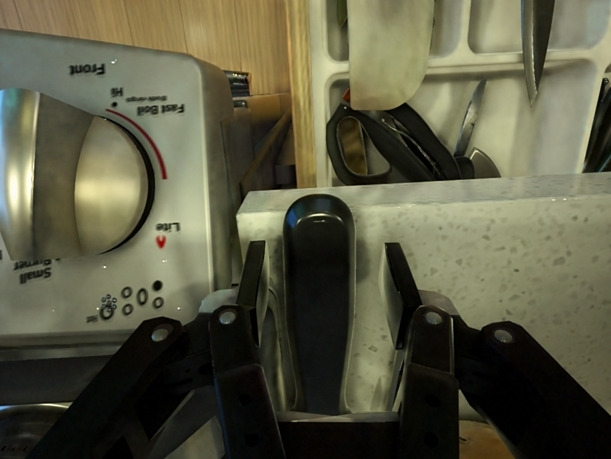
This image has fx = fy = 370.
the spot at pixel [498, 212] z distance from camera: 15.9 cm.
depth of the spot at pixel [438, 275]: 17.0 cm.
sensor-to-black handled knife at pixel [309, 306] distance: 15.5 cm.
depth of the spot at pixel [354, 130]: 28.6 cm.
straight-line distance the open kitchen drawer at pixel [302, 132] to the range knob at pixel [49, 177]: 13.4 cm.
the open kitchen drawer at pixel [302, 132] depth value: 21.4 cm.
